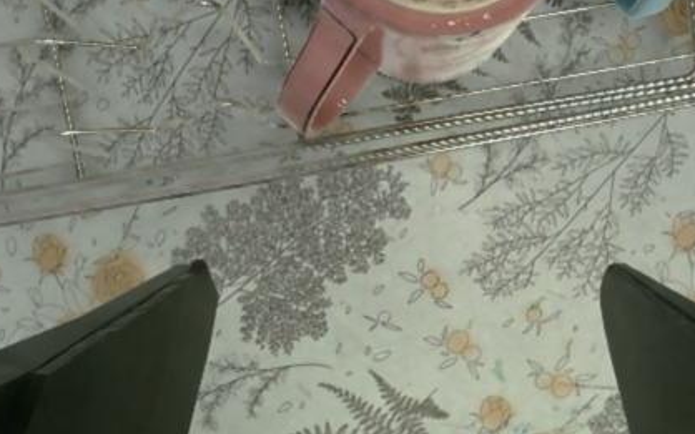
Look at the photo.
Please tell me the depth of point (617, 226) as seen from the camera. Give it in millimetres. The depth is 342 mm.
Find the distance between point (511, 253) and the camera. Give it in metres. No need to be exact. It's 0.35 m away.
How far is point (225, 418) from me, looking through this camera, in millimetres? Looks like 367 mm.
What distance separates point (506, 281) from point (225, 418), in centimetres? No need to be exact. approx 17 cm
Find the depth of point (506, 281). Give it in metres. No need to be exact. I'd say 0.35 m.
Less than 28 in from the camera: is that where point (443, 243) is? yes
